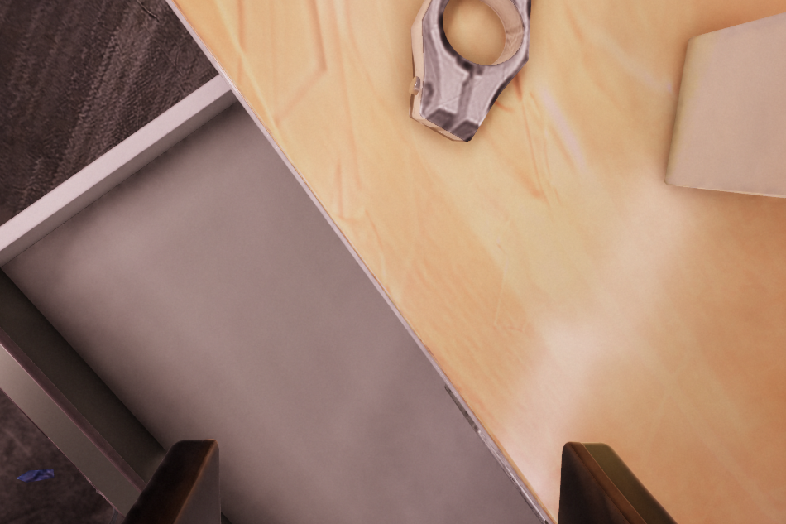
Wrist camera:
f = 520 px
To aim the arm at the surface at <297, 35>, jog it two centimetres to the left and nine centimetres up.
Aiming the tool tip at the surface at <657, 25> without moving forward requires eight centimetres to the right and nine centimetres up.
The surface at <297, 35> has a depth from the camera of fourteen centimetres.
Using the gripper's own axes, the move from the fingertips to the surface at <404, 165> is one centimetre to the right, five centimetres up and seven centimetres forward.
